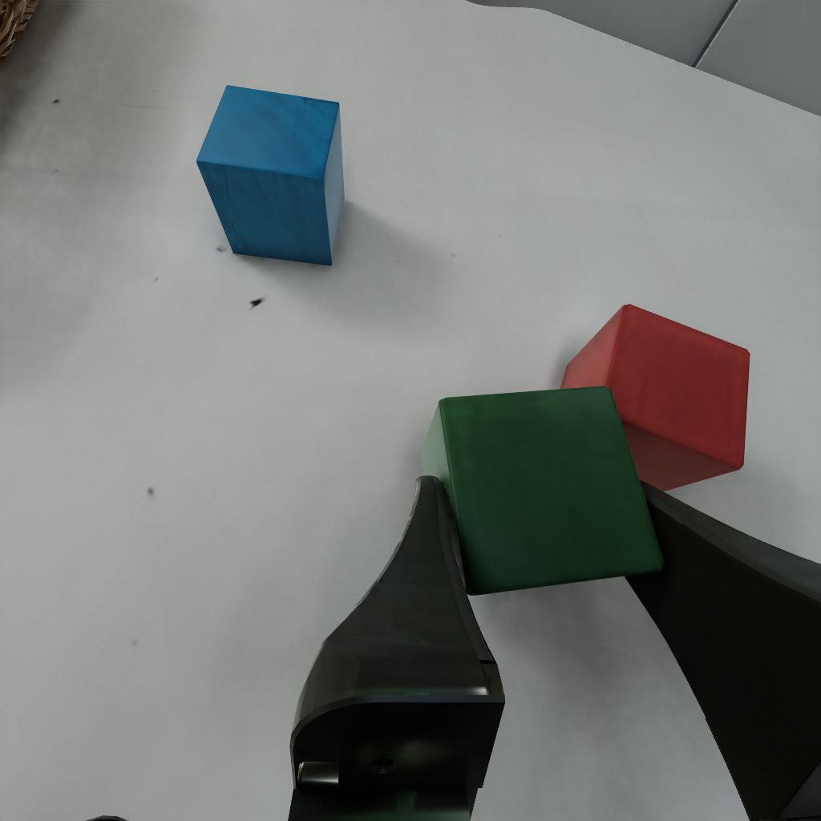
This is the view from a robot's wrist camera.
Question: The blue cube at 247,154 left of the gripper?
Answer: Yep.

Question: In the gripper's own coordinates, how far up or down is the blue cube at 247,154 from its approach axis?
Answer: Up by 10.3 cm.

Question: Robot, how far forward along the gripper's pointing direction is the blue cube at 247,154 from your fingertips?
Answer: Approximately 9.3 cm.

